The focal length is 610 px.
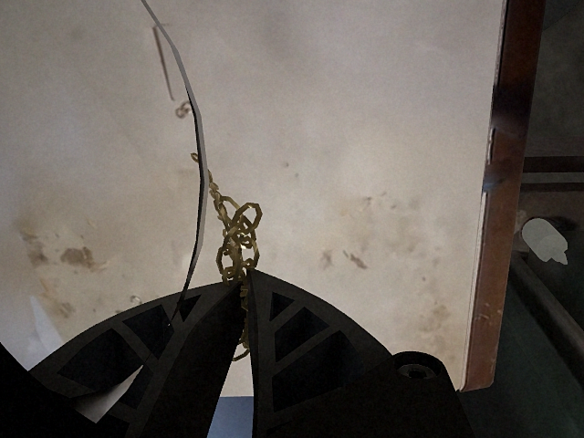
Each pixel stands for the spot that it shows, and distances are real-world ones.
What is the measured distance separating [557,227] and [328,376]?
2.261 feet

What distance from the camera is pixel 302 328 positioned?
0.375 ft

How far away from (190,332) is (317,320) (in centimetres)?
2.3

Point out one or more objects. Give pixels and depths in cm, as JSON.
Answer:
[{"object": "gold chain", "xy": [237, 244], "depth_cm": 13.2}]

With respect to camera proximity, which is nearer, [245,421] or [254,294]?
[254,294]

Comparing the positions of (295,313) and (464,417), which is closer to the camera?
(464,417)

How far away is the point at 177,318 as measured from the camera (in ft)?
0.355

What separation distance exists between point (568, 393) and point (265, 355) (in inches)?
17.80

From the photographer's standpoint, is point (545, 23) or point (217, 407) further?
point (545, 23)

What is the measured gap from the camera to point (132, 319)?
0.358 feet

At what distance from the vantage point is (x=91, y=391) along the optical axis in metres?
0.085

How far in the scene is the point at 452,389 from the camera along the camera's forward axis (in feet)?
0.238

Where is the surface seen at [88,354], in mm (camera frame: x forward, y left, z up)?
(98, 33, -22)

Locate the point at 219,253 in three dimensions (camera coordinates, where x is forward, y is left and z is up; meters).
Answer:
(0.131, 0.016, -0.007)

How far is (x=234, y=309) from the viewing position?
130 millimetres

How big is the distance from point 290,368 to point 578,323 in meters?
0.593

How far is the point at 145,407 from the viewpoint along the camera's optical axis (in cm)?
8.2

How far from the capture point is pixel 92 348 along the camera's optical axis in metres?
0.098
